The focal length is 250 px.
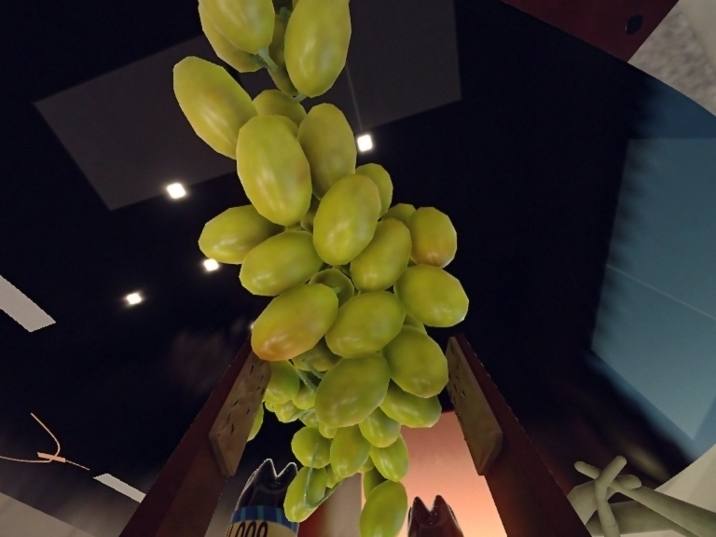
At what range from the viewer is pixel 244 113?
0.248 ft

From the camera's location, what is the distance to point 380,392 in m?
0.082

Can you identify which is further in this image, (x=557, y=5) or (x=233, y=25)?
(x=557, y=5)

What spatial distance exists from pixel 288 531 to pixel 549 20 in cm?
50.2

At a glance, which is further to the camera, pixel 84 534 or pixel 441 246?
pixel 84 534

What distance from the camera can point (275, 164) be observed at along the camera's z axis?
0.067m

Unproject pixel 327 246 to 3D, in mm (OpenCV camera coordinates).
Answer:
(-10, -7, 78)

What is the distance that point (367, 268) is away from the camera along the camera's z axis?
0.280 feet

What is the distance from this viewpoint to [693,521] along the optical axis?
0.716 feet

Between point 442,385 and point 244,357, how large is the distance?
2.72 inches

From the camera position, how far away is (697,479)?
99.7 centimetres

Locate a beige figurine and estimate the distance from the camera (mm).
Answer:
(609,517), 247 mm

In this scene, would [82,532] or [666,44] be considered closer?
[666,44]

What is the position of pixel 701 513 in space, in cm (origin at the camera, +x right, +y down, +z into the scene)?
(30.2, 21.5, 22.0)

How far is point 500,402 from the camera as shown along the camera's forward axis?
0.075m

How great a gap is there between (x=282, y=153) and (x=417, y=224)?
0.175 ft

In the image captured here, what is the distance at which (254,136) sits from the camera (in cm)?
6.6

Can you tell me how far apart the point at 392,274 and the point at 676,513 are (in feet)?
1.235
